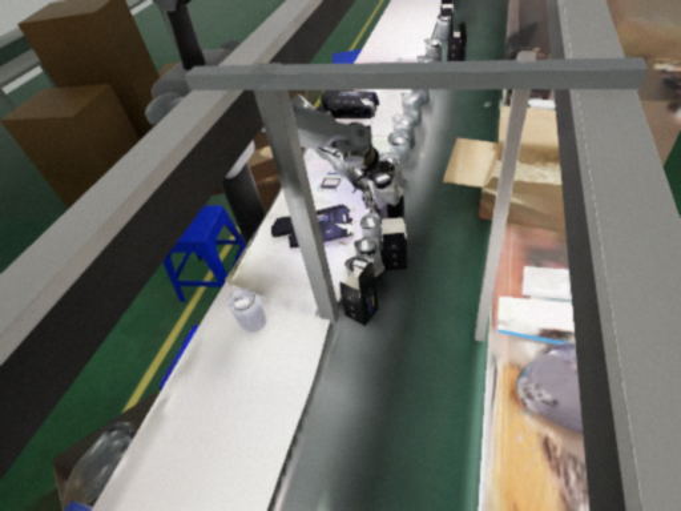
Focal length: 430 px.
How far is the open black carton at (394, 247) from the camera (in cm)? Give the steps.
Real size ≈ 17.7 cm
Edges: (394, 218), (394, 270)
Size in the image = 270 − 218 = 52 px
Depth = focal length × real size / size in the image = 430 × 17.7 / 52 = 146.4 cm
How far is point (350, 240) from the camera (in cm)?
156.7
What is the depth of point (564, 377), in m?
1.028
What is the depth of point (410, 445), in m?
1.065
